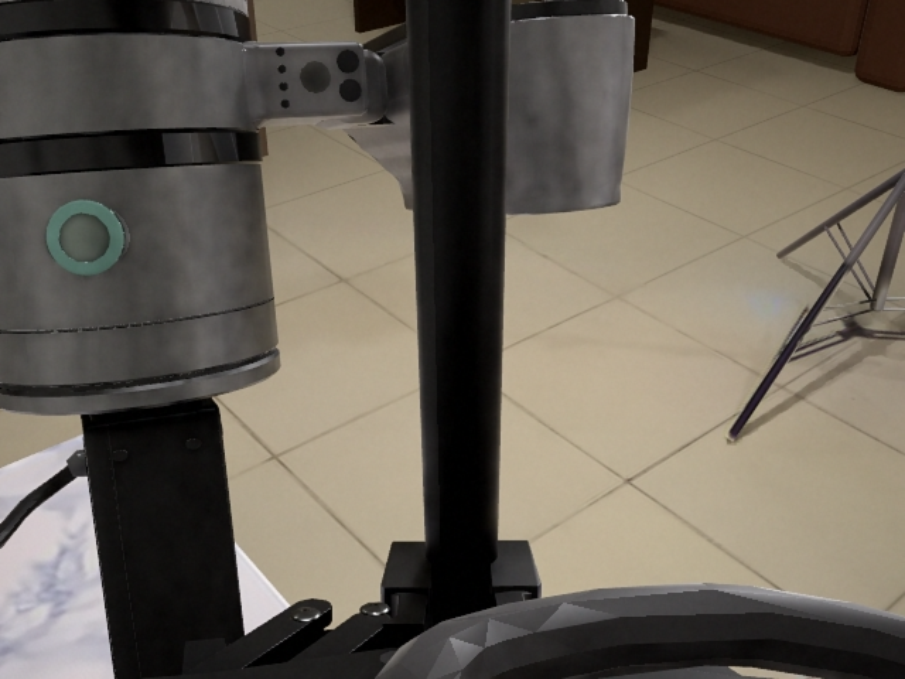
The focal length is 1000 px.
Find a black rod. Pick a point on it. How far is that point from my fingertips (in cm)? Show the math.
Where the fingertips would meet: at (461, 589), depth ≈ 17.6 cm
Black rod: at (456, 507), depth ≈ 15.3 cm
Forward = object depth - fingertip depth = 15.3 - 17.6 = -2.3 cm
Right of the fingertips ≈ -0.1 cm
Down from the fingertips ≈ -1.8 cm
Total distance = √(forward² + right² + down²) = √((-2.3)² + (-0.1)² + (-1.8)²) = 2.9 cm
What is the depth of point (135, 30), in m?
0.169
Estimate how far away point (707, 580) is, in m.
1.415
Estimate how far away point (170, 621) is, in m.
0.191
